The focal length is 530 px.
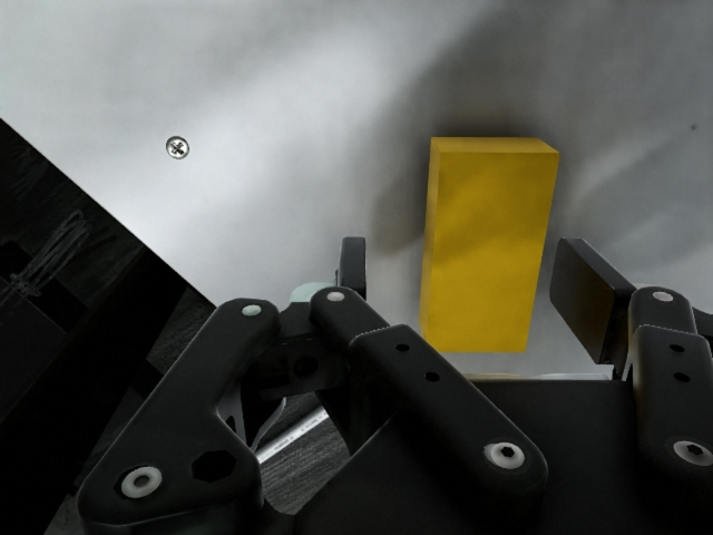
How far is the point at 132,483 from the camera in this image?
7.0 centimetres

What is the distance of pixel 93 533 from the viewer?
6.8 cm

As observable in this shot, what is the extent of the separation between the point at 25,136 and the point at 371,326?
5.07 inches

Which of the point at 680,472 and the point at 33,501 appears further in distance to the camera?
the point at 33,501

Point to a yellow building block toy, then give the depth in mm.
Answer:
[514,181], 144 mm

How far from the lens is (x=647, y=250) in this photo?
0.18m

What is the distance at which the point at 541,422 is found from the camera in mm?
86

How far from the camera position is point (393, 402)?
0.09 m

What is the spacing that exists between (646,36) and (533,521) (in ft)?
0.47

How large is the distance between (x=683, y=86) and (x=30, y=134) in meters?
0.20

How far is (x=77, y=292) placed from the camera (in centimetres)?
113.6

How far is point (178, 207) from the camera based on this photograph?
172 mm

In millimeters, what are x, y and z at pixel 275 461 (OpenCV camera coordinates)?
(-208, 501, 1356)

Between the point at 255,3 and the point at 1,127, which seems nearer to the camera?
the point at 255,3

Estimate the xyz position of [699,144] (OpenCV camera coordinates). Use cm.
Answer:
(10.7, -3.8, 16.4)

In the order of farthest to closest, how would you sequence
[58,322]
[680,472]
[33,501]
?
[58,322] > [33,501] > [680,472]

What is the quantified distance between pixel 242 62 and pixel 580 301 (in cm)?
11.8

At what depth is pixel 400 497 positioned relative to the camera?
0.07m
